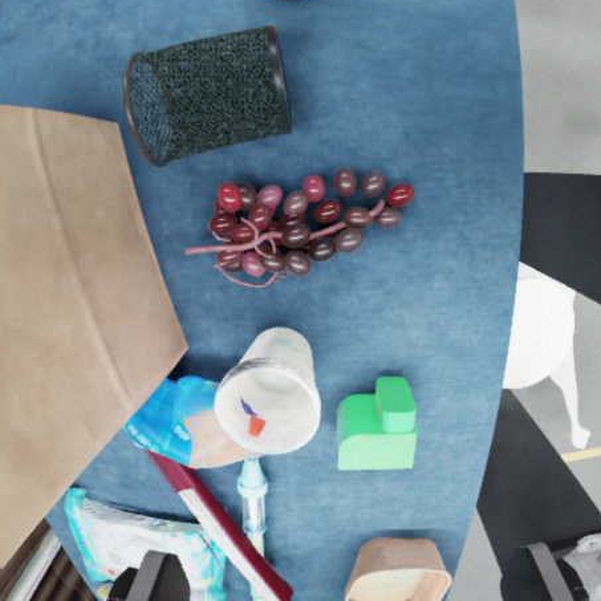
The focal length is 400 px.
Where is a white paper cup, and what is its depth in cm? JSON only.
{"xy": [289, 401], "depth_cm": 31.9}
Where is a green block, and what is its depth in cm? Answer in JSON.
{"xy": [361, 418], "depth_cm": 31.7}
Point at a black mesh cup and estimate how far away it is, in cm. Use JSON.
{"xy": [275, 51], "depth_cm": 21.1}
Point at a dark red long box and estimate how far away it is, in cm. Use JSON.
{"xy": [190, 492], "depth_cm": 35.7}
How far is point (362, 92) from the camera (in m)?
0.289
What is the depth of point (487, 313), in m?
0.336
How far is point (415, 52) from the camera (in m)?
0.280
